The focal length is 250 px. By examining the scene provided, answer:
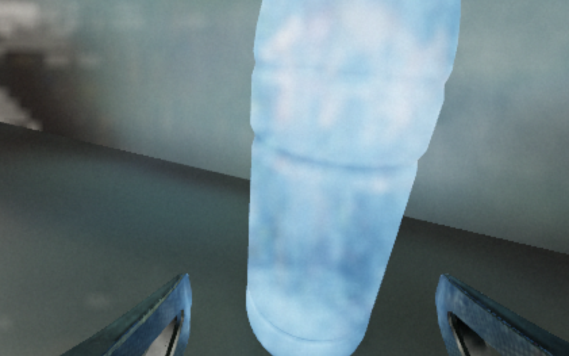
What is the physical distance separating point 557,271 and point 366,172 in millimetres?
279

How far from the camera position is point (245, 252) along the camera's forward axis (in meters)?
0.225

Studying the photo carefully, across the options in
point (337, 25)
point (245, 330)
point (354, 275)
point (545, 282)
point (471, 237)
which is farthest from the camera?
point (471, 237)

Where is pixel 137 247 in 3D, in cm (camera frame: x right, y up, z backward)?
(-12.3, -5.7, -22.3)

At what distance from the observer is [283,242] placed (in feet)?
0.360

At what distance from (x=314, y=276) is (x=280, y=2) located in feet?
0.343

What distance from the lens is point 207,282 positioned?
19.7 centimetres

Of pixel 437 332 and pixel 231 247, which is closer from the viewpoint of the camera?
pixel 437 332

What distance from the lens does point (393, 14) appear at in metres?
0.064

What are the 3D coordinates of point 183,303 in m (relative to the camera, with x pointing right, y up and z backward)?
(-0.035, -0.044, -0.095)

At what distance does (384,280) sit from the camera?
0.209 meters

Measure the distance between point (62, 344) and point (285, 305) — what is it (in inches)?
5.31

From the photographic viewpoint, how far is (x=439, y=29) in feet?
0.227

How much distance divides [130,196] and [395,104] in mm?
294

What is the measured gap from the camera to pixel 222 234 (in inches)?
9.55

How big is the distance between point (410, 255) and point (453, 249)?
0.162ft

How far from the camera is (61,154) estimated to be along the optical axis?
1.177 feet

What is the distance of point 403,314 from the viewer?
0.604 feet

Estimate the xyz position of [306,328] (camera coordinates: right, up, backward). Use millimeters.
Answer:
(11, -72, -127)

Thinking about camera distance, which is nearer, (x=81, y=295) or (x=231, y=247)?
(x=81, y=295)

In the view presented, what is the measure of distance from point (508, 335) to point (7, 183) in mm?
427

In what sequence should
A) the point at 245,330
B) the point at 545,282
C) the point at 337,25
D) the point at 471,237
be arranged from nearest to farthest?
the point at 337,25 → the point at 245,330 → the point at 545,282 → the point at 471,237

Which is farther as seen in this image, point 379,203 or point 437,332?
point 437,332
